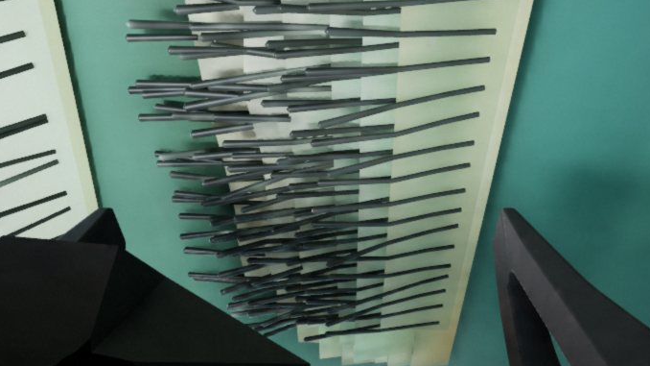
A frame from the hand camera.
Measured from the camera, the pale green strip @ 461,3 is 5 inches away.
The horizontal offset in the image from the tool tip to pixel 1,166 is 3 inches to the left.
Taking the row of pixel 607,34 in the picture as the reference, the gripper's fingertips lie below it.
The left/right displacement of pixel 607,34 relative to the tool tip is 3 inches to the right.
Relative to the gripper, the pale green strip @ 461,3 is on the right.
